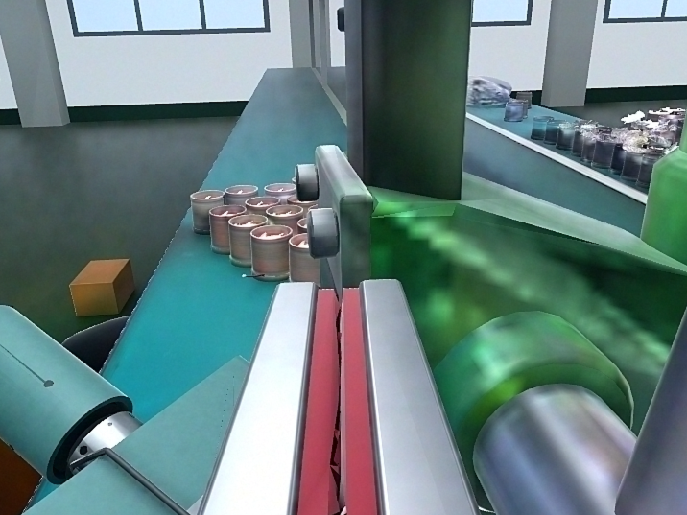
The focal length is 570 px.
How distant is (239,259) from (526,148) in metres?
1.043

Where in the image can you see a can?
(267, 252)

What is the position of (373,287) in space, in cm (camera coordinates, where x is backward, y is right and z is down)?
(-7.1, 0.4, 0.4)

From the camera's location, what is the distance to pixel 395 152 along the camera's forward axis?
4.87 inches

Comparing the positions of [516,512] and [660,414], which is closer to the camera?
[660,414]

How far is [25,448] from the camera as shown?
0.242m

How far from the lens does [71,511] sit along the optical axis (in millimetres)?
207

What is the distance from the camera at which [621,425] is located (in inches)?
4.04

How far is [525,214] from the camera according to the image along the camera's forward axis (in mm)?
132

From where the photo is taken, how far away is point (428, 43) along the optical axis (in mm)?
116

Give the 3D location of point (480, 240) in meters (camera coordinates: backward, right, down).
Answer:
(-0.116, 0.028, -0.004)

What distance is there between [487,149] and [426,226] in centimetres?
153.5

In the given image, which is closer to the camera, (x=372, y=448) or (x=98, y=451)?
(x=372, y=448)

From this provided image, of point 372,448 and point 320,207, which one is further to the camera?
point 320,207

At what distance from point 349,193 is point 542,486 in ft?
0.206

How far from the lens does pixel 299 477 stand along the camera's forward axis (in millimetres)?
40

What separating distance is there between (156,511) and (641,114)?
4.571 feet

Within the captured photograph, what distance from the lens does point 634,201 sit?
1.074 meters
